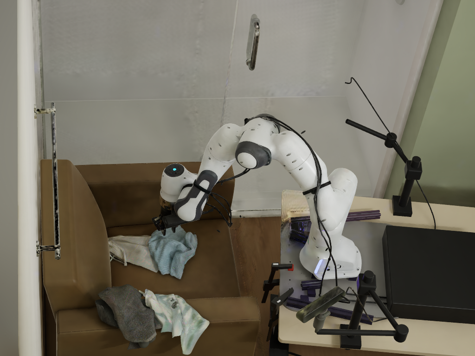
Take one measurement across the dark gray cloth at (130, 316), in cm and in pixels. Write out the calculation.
True span: about 24.4 cm
Opposite edges: (105, 288), (152, 341)
Span in pixels = sqrt((152 - 105)^2 + (341 - 288)^2) = 71 px
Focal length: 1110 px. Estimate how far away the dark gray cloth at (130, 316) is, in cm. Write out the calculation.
Distance = focal length * true span / span in pixels = 1110 * 24.4 / 71 = 381.5 cm
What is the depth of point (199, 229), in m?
4.44
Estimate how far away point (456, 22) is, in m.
4.20
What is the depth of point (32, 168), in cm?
325.5
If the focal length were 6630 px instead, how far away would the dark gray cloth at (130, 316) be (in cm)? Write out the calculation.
Distance = focal length * true span / span in pixels = 6630 * 24.4 / 71 = 2278.5 cm
